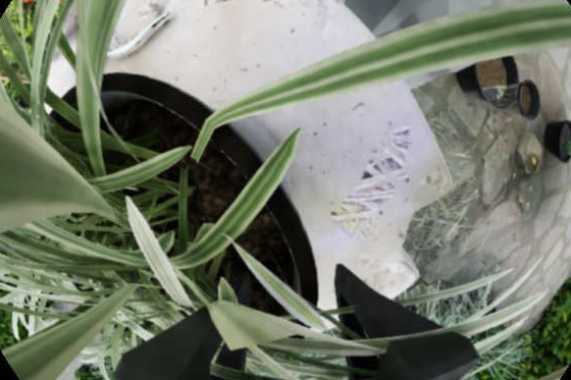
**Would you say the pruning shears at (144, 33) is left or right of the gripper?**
Left

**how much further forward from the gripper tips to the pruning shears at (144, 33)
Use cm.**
14.7 centimetres

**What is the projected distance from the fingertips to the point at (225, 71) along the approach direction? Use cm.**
15.1 centimetres

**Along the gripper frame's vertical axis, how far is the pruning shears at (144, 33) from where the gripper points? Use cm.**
17.6 centimetres up

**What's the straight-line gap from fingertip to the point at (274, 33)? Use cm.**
21.4 centimetres

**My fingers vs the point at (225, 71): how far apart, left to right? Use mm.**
65 millimetres left

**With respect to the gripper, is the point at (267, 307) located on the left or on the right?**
Left

